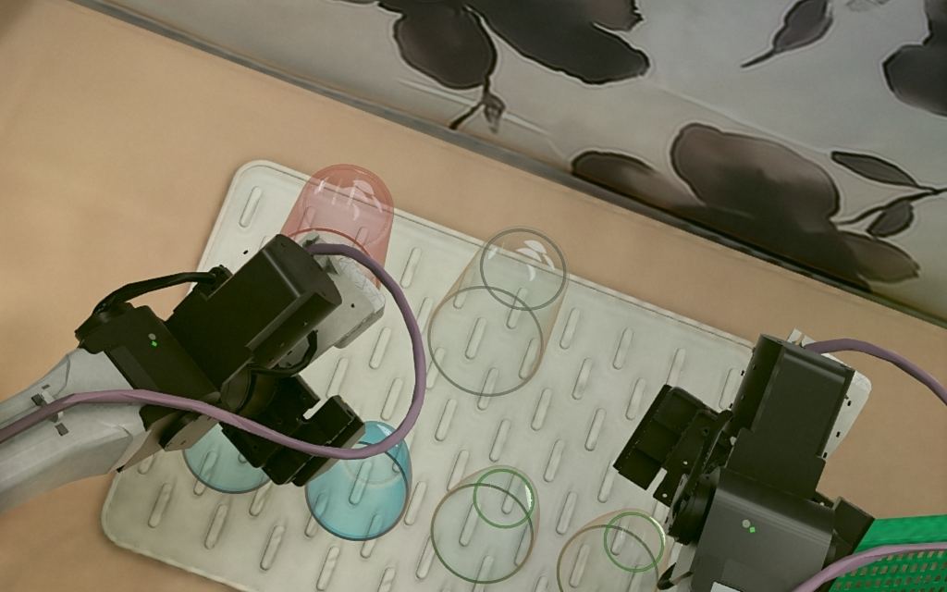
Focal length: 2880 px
the clear cup at (485, 305) range from camera: 1.9 m
